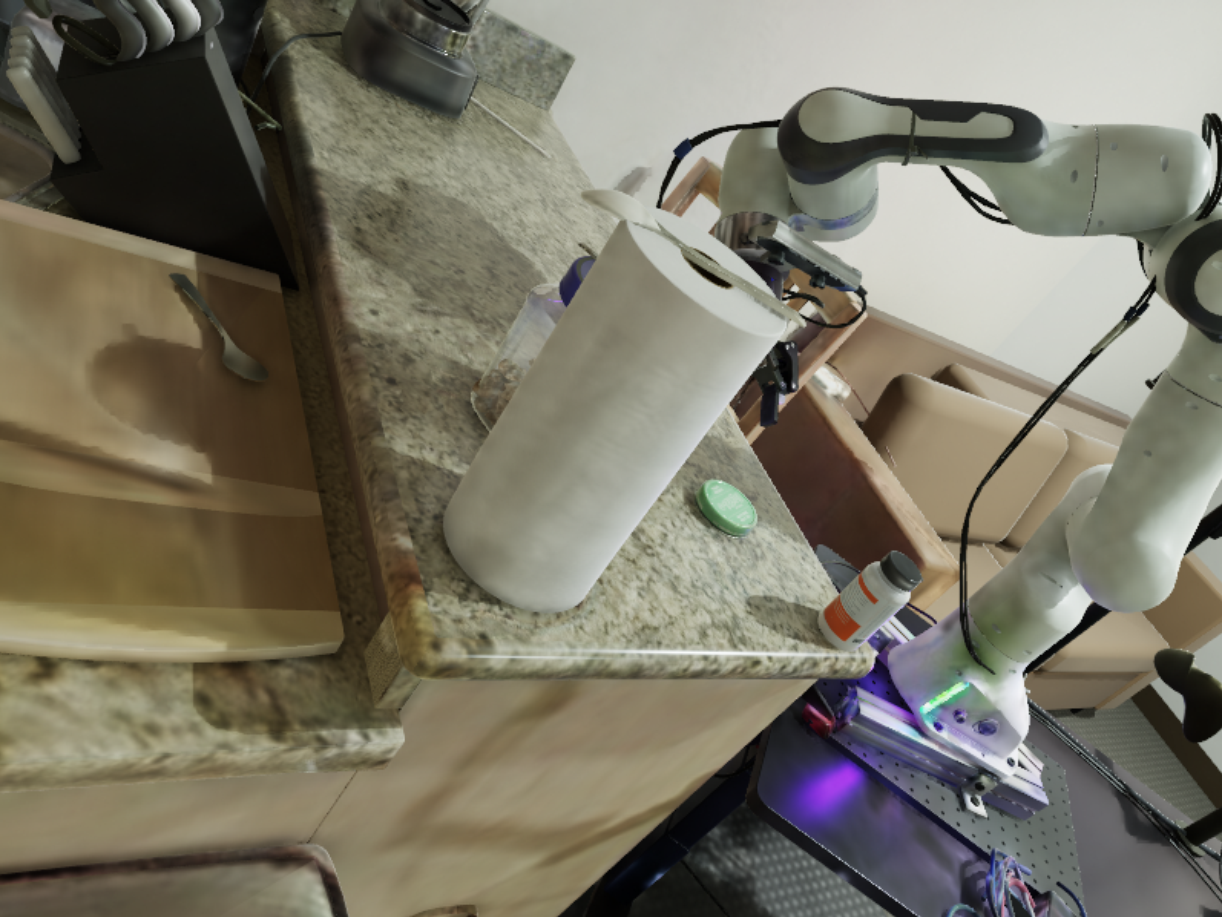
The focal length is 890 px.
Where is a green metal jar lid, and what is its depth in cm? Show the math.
Location: (725, 500)
Endpoints: (702, 485), (750, 533)
Span in pixels = sqrt((750 - 702)^2 + (533 - 485)^2) = 68 px
Physical span ≈ 7.0 cm
Depth = focal length * physical span / span in pixels = 890 * 7.0 / 68 = 91.6 cm
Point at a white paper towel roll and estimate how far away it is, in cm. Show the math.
Location: (554, 502)
Endpoints: (522, 380), (673, 477)
Span in pixels = sqrt((673 - 522)^2 + (477 - 380)^2) = 179 px
Physical span ≈ 12.6 cm
Depth = focal length * physical span / span in pixels = 890 * 12.6 / 179 = 62.6 cm
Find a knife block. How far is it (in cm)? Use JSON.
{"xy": [189, 178], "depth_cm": 87.0}
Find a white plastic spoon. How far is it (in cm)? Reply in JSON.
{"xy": [617, 209], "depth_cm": 55.8}
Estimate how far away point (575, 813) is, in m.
0.983
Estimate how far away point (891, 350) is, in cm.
239.0
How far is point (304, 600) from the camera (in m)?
0.690
